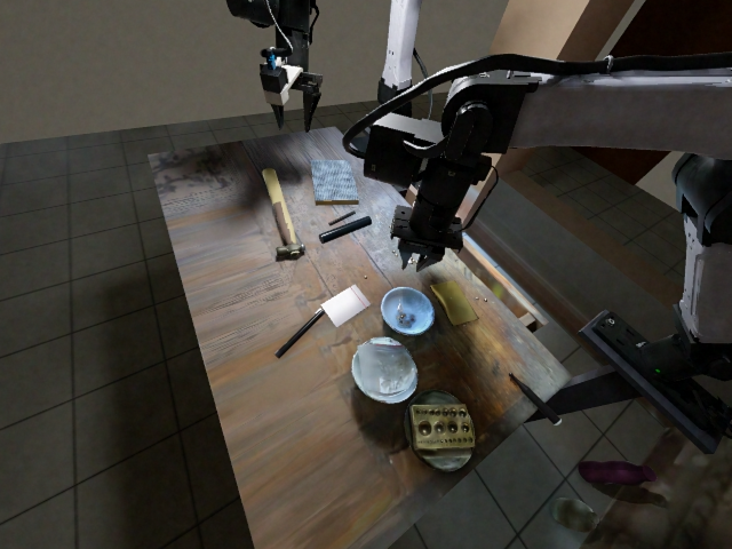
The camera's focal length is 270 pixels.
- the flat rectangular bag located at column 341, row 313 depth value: 458 mm
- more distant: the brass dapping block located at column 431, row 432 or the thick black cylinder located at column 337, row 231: The thick black cylinder
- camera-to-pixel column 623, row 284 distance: 1127 mm
